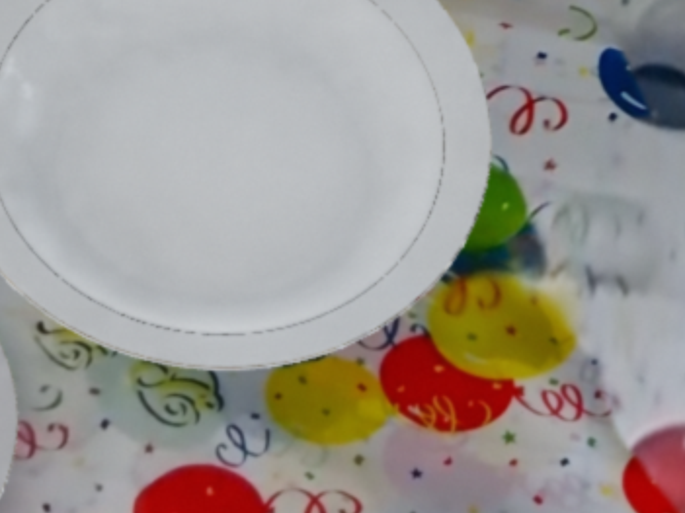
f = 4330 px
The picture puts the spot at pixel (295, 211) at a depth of 1.56 metres.
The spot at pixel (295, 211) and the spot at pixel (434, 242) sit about 0.06 metres from each other.
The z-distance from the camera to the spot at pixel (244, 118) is 1.58 metres.
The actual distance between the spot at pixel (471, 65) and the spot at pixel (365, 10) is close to 0.05 metres.
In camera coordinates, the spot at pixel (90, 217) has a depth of 1.56 metres.
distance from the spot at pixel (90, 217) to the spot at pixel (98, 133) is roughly 0.04 metres
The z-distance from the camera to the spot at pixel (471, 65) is 1.57 metres.
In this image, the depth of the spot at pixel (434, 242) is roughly 1.53 metres.
